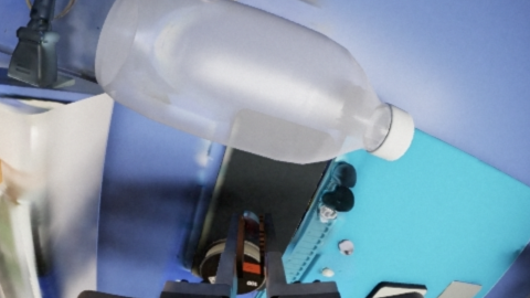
**Question:** Could you tell me the width of the clear plastic bottle located at <272, 67>?
**Answer:** To grasp the clear plastic bottle located at <272, 67>, the gripper must open about 0.059 m.

**Question:** At what distance from the camera does the power cord located at <28, 64> appear?
**Answer:** From the lens, the power cord located at <28, 64> is about 0.106 m away.

**Question:** From the camera, how far is the clear plastic bottle located at <272, 67>?
**Answer:** The z-distance from the camera to the clear plastic bottle located at <272, 67> is 0.111 m.

